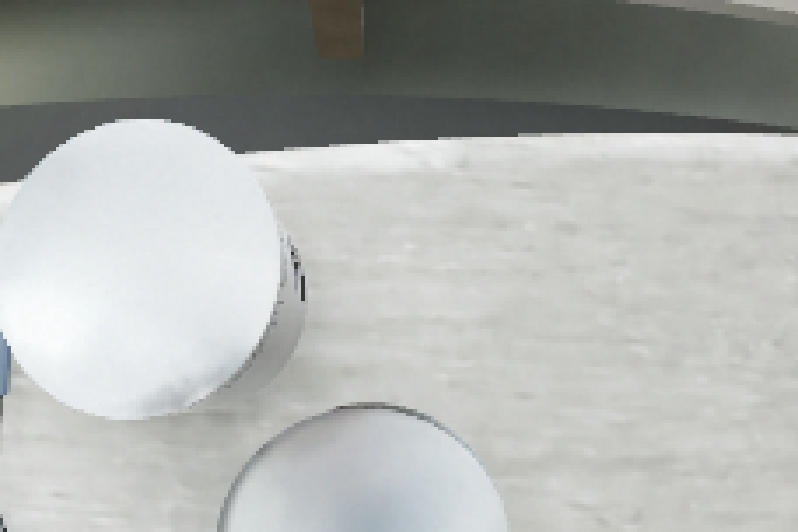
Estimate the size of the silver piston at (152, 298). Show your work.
Real span ≈ 7.1 cm
Opposite edges: (73, 140), (208, 409)
Span in pixels = √((208 − 73)² + (409 − 140)²) = 301 px
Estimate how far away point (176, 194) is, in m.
0.17
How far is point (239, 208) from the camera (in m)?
0.18
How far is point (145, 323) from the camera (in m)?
0.17
